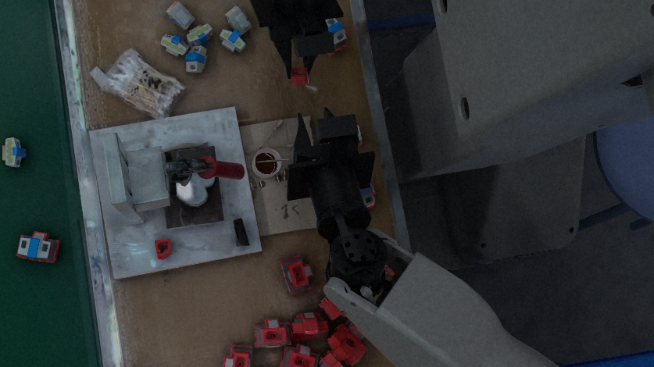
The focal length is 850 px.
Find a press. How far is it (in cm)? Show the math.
Pixel: (155, 212)
Endpoints: (161, 118), (188, 265)
Size in the image = √((188 − 161)² + (265 − 118)²) = 149 px
Real size ≈ 20.1 cm
Depth = focal length × real size / size in the image = 850 × 20.1 / 149 = 114.7 cm
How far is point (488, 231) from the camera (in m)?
1.59
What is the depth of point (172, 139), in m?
1.15
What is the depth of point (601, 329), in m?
1.99
